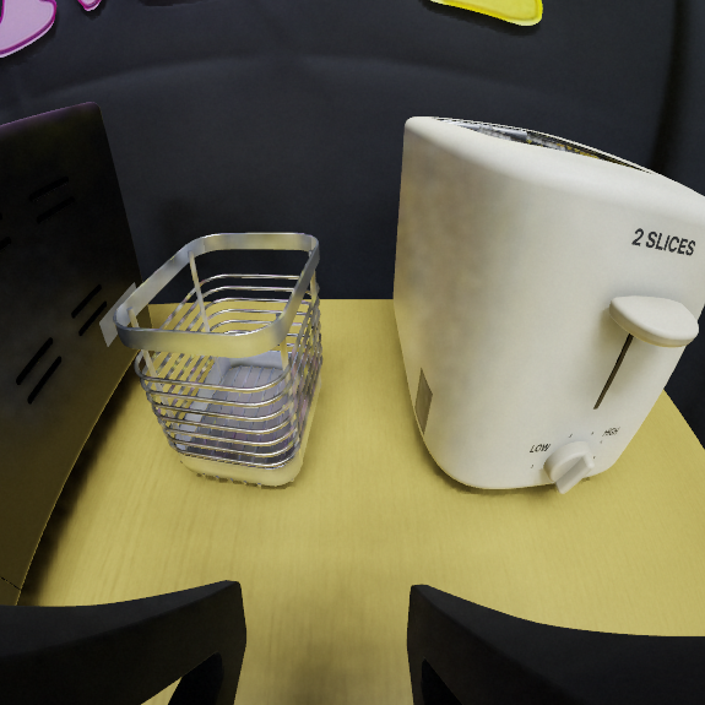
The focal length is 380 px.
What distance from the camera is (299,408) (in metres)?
0.180

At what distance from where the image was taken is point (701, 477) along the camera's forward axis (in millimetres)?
177

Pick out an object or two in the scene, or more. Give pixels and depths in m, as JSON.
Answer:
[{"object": "white toaster", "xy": [543, 280], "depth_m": 0.109}, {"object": "silver wire basket", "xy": [240, 434], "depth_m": 0.213}]

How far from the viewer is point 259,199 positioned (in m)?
0.424

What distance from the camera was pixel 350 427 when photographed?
22.9 cm

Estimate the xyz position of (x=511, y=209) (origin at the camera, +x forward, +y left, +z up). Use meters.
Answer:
(0.105, -0.049, 0.044)

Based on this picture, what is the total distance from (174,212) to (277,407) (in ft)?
1.075

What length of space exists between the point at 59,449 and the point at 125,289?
11.3 centimetres

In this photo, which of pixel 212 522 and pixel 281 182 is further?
pixel 281 182

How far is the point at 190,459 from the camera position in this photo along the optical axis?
0.182 meters

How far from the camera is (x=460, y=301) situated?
0.142m

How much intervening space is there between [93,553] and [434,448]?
19.1 centimetres

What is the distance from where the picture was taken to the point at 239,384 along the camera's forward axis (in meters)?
0.247

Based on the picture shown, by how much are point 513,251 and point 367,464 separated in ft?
0.465

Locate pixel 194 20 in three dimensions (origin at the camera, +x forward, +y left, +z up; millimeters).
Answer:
(264, 163, 343)

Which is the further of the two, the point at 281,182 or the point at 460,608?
the point at 281,182

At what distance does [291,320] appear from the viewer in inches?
5.72

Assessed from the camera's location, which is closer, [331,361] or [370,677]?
[370,677]
